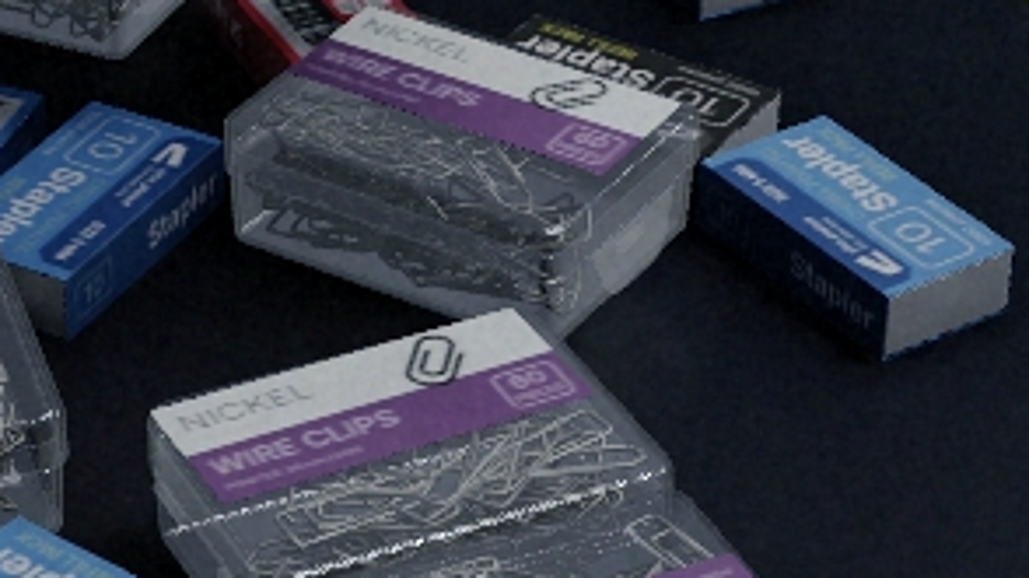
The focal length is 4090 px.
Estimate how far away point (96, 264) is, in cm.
68.4
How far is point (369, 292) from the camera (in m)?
0.70
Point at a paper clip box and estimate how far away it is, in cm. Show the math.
Pixel: (229, 499)
Endpoints: (168, 544), (594, 375)
Size in pixels = √((594 - 168)² + (544 - 375)²) = 458 px
Real size ≈ 7.1 cm
Depth = focal length · real size / size in pixels = 4090 · 7.1 / 458 = 63.4 cm
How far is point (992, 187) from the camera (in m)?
0.72
